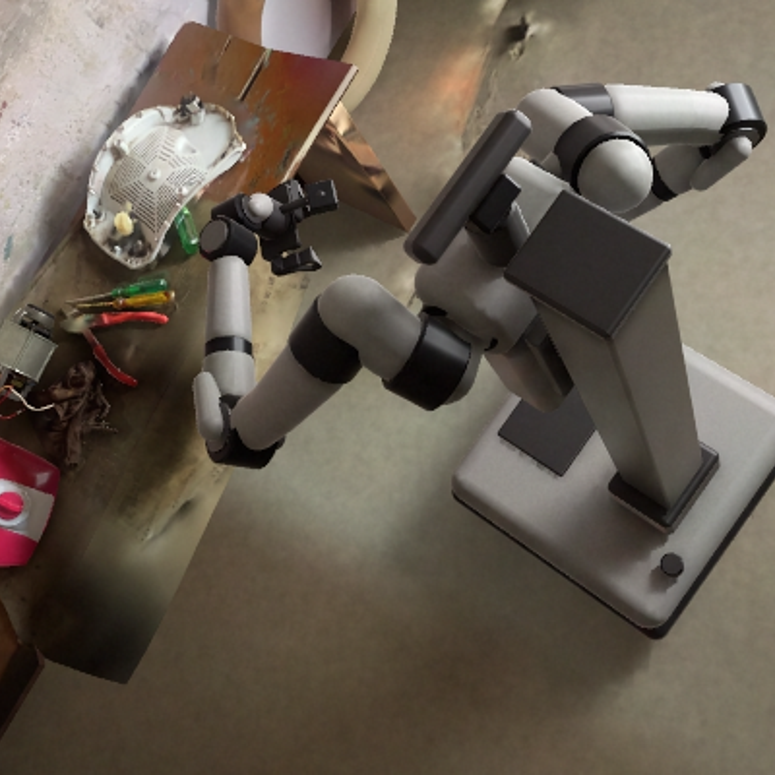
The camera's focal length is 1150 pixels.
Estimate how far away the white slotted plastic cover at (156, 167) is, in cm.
212.1
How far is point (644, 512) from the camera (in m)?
1.973
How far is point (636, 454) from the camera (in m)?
1.639
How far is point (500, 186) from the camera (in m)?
1.138
